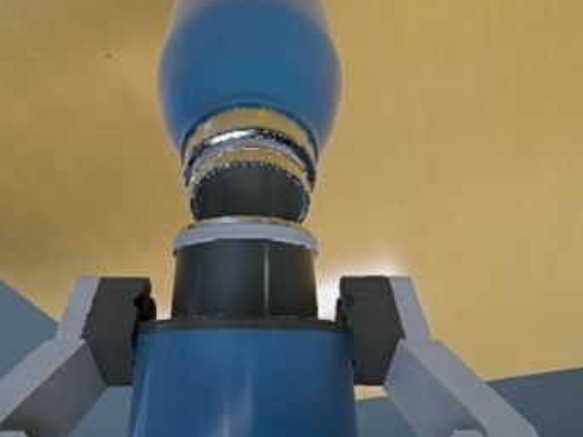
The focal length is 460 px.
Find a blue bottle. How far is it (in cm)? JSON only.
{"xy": [245, 70], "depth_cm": 13.3}
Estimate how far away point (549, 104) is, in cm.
38.7
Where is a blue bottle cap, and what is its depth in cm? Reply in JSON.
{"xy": [221, 388], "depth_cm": 7.2}
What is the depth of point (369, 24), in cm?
33.6
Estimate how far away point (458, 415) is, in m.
0.078
